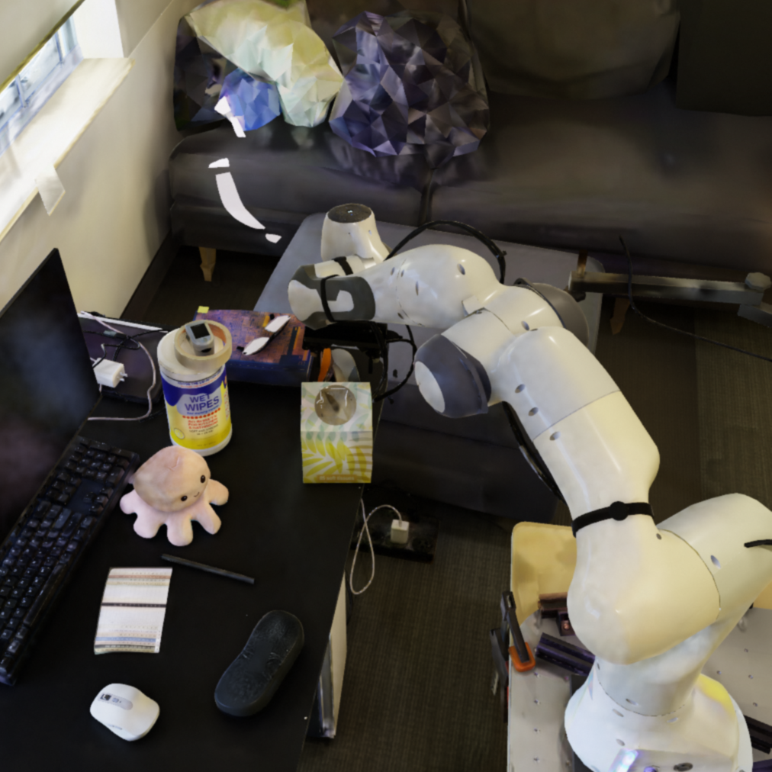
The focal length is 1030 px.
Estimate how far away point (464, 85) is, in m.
2.97
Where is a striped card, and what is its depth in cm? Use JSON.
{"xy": [146, 595], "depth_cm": 155.6}
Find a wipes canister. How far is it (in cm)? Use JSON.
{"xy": [191, 418], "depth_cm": 169.7}
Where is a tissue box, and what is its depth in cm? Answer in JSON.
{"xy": [324, 447], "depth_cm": 164.8}
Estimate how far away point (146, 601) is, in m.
1.55
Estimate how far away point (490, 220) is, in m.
2.85
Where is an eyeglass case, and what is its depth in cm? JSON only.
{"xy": [286, 644], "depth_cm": 143.4}
